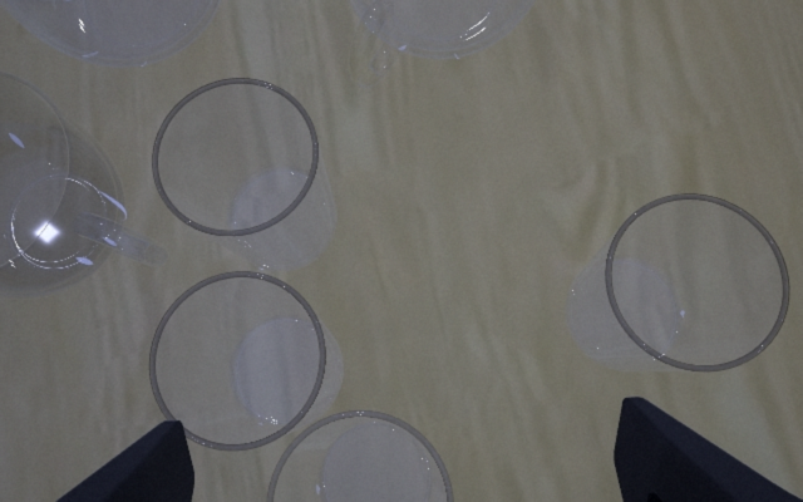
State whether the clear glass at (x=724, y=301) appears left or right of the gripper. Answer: right
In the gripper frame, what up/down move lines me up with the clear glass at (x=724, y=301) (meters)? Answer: down 0.046
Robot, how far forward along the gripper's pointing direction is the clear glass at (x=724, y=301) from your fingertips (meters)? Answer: 0.112
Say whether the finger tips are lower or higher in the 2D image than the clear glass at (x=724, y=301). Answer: lower
